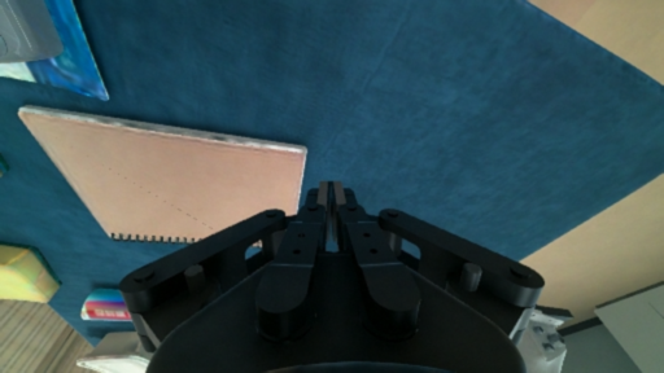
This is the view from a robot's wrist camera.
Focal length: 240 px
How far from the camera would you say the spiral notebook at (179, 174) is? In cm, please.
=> about 22.1 centimetres
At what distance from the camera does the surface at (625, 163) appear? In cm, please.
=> about 24.8 centimetres
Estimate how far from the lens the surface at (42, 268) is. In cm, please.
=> about 31.9 centimetres
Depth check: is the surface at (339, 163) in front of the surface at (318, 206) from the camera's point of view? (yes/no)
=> no
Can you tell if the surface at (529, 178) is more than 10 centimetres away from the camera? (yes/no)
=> yes
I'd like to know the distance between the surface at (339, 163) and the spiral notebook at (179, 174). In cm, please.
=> about 14.8 centimetres
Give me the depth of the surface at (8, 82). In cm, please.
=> about 17.0 centimetres
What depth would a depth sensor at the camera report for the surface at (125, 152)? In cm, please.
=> about 20.3 centimetres
